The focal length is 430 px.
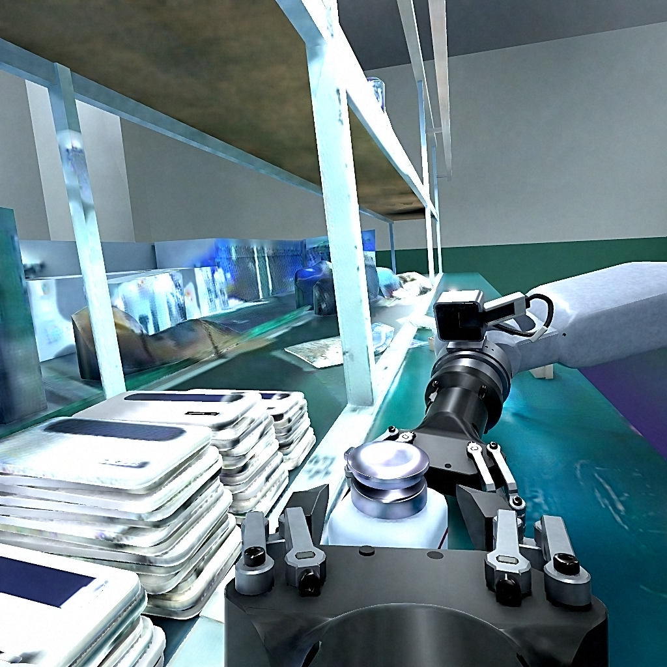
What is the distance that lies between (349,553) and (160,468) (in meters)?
0.177

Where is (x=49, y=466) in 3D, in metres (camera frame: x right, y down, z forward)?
(-0.181, 0.085, 0.275)

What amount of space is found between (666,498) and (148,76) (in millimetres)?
880

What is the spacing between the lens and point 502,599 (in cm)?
10.2

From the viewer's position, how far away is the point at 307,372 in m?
0.851

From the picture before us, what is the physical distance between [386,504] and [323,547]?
83 mm

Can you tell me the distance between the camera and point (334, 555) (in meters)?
0.127

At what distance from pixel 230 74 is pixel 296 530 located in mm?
772

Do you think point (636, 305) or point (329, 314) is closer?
point (636, 305)

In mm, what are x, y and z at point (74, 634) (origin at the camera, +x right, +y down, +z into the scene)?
(-121, 140, 201)

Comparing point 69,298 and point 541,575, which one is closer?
point 541,575

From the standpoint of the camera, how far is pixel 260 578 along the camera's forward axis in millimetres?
107

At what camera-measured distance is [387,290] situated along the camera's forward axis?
7.073 ft

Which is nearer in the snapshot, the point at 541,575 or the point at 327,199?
the point at 541,575

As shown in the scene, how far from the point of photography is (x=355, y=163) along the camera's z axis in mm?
1460

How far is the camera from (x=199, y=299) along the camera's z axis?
1.913 m

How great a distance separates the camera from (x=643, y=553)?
0.311 m
